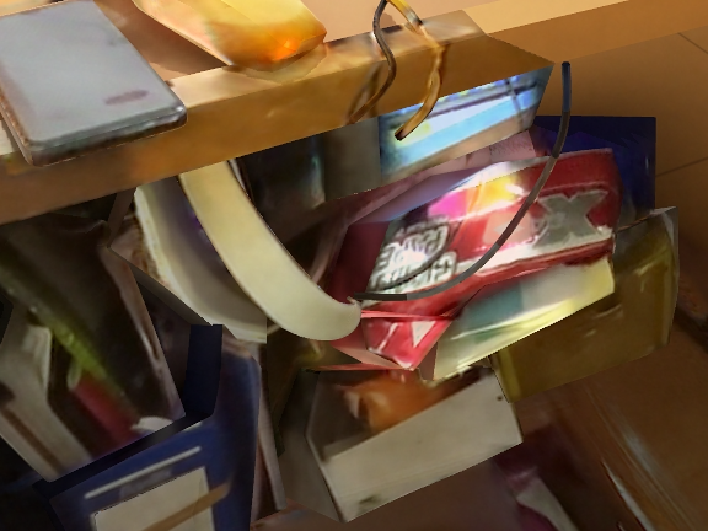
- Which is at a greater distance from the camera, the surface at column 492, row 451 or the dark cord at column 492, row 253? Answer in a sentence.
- Depth comparison of the surface at column 492, row 451 and the dark cord at column 492, row 253: the farther is the surface at column 492, row 451.
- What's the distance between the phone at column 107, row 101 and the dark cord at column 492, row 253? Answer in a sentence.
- distance from the phone at column 107, row 101 to the dark cord at column 492, row 253 is roughly 298 millimeters
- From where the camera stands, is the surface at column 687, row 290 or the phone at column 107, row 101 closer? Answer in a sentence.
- Of the surface at column 687, row 290 and the phone at column 107, row 101, the one in front from the camera's view is the phone at column 107, row 101.
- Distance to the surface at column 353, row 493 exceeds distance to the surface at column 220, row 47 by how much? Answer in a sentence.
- The extra depth of the surface at column 353, row 493 over the surface at column 220, row 47 is 291 millimeters.
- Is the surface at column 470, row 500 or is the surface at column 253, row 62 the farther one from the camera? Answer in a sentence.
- Between the surface at column 470, row 500 and the surface at column 253, row 62, the more distant from the lens is the surface at column 470, row 500.
